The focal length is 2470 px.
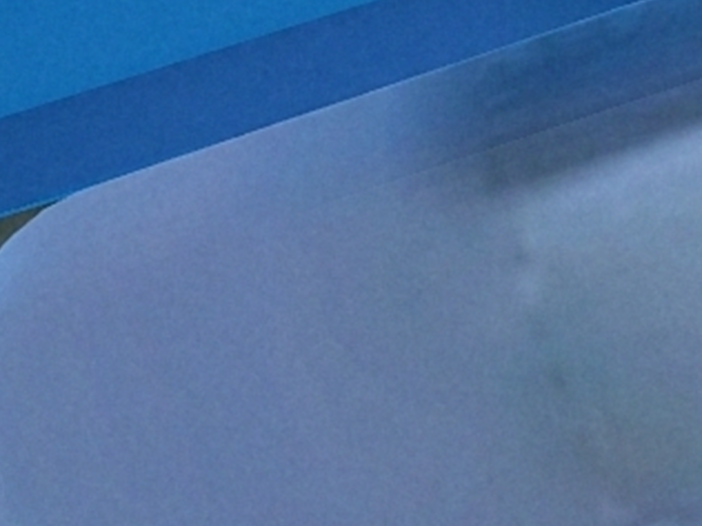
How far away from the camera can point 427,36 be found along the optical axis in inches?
34.07

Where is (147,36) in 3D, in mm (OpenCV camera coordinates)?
(-68, -76, 836)

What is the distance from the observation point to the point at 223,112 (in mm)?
878

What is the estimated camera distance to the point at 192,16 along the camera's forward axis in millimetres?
826

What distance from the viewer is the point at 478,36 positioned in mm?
862

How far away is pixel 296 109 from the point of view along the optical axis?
0.873 m

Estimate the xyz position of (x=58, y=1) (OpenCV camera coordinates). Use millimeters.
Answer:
(-89, -80, 766)

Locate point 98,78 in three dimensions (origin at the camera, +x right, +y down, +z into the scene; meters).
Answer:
(-0.088, -0.065, 0.876)

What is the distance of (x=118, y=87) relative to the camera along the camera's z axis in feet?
2.908

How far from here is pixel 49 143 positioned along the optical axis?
0.890 m

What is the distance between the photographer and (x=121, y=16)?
2.633ft

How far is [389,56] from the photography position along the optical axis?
868 mm
